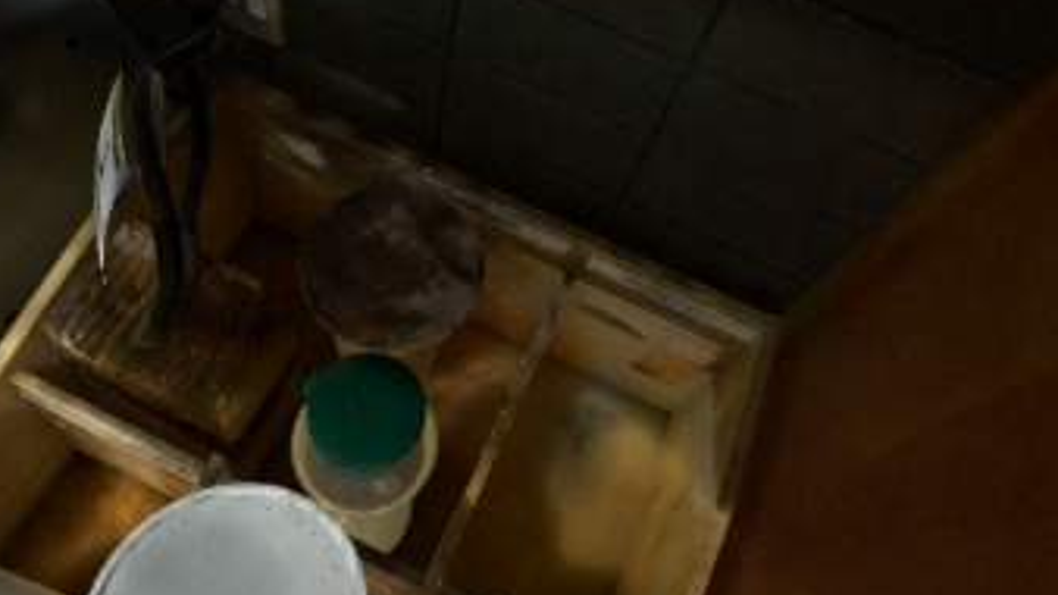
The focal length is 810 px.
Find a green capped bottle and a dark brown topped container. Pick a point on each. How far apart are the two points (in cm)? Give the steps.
Green capped bottle: pixel (380, 471), depth ≈ 26.9 cm
Dark brown topped container: pixel (355, 264), depth ≈ 37.0 cm
Difference in the image plane ≈ 6.8 cm
Depth difference = 37.0 - 26.9 = 10.1 cm
Total distance = √(difference in the image plane² + depth difference²) = √(6.8² + 10.1²) = 12.2 cm
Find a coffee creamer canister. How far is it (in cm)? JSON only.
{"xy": [264, 587], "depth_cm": 23.6}
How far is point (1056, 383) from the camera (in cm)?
17.8
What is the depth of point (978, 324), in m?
0.221
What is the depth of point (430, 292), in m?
0.368
